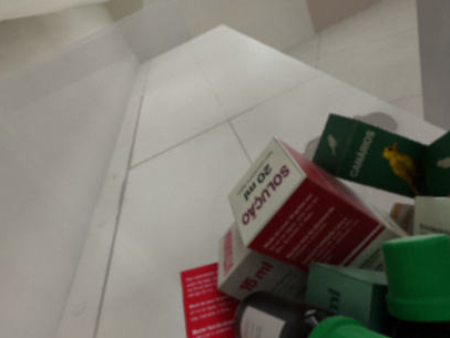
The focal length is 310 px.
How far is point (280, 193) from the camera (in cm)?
11.8
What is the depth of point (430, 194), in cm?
13.6
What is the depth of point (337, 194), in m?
0.123
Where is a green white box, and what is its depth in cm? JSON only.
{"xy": [397, 163], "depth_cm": 14.6}
